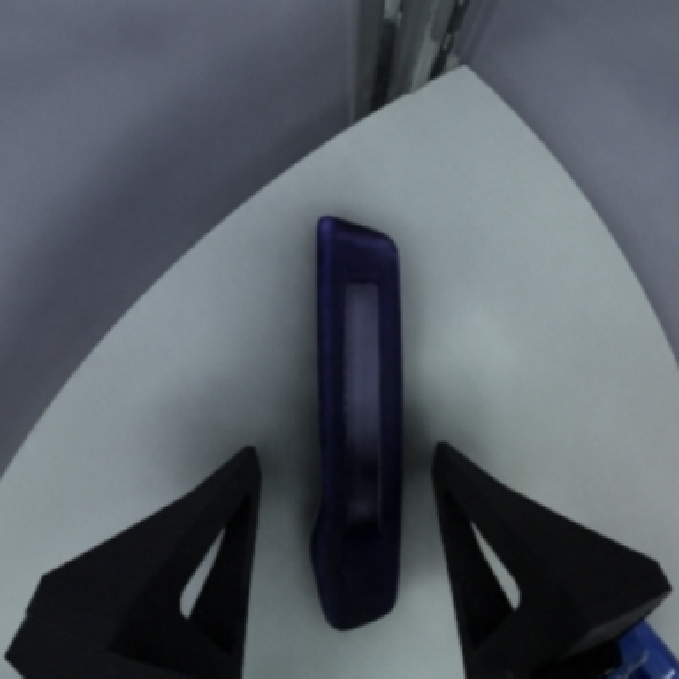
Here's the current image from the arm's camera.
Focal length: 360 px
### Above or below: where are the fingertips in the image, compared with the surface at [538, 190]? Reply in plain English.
The fingertips appear below the surface at [538, 190] in the image.

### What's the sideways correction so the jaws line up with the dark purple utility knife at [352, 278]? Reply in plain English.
Should be 0.1 inches right.

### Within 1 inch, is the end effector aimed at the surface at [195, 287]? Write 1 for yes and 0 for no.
0

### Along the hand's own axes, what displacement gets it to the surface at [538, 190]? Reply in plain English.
Should be 2.9 inches right, 3.2 inches up and 1.7 inches forward.

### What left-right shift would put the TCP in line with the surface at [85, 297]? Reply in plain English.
4.8 inches left, more or less.

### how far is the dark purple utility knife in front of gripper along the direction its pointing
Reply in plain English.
Something like 0.7 inches.

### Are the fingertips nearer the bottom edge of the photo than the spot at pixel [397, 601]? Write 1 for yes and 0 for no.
0.

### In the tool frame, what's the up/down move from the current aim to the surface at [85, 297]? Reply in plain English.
Looks like 1.6 inches up.

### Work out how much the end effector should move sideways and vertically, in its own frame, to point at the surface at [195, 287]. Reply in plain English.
To line the gripper up with the surface at [195, 287] in its own frame, it should move 2.0 inches left and 1.9 inches up.

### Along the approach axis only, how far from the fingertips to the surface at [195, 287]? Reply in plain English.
Still 1.1 inches.

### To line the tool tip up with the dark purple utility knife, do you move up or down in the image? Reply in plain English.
Up, in the camera frame.

